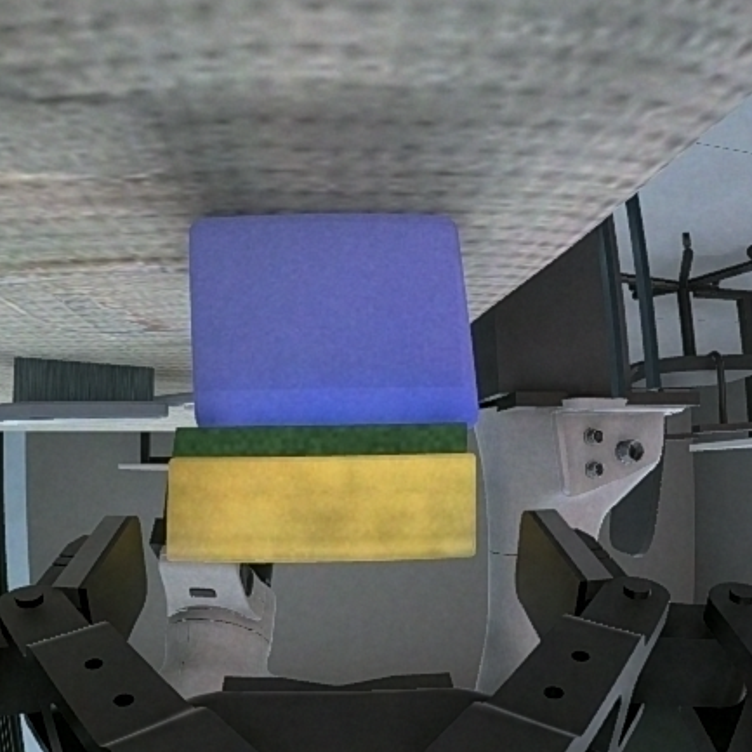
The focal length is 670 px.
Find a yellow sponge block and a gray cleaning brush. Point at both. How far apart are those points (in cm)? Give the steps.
Yellow sponge block: at (287, 469), depth ≈ 14.5 cm
Gray cleaning brush: at (37, 396), depth ≈ 35.0 cm
Difference in the image plane ≈ 15.0 cm
Depth difference = 35.0 − 14.5 = 20.5 cm
Total distance = √(difference in the image plane² + depth difference²) = √(15.0² + 20.5²) = 25.4 cm
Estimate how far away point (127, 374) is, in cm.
38.4
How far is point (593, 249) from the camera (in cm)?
60.7
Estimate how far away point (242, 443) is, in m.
0.147
